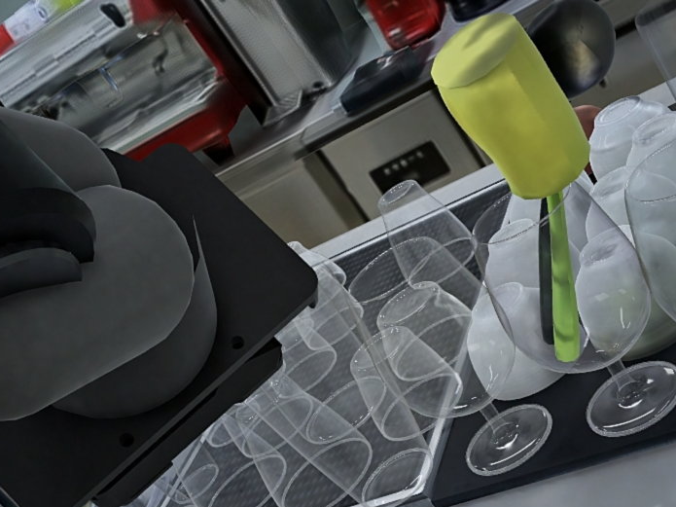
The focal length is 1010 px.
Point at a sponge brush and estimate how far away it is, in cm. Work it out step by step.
Position in the image: (553, 148)
Edges: (459, 30), (566, 186)
Size in pixels = √((566 - 459)² + (186 - 30)²) = 189 px
Actual size ≈ 8.8 cm
Depth = focal length × actual size / size in pixels = 1010 × 8.8 / 189 = 47.0 cm
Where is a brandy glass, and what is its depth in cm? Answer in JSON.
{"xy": [409, 296], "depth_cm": 54.3}
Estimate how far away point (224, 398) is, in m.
0.30
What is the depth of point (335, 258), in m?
1.08
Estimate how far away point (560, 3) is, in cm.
48.2
